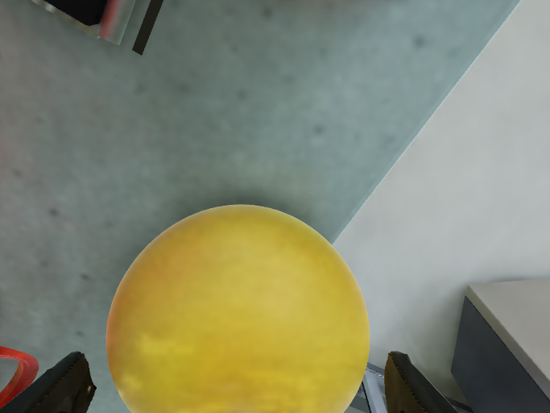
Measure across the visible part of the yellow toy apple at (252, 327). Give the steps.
Actual size: about 6.9 cm
Opposite edges: (106, 327), (369, 327)
Size in pixels = 369 - 106 = 263 px
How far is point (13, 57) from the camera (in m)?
0.108
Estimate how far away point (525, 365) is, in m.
0.845
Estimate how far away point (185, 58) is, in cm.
10.8
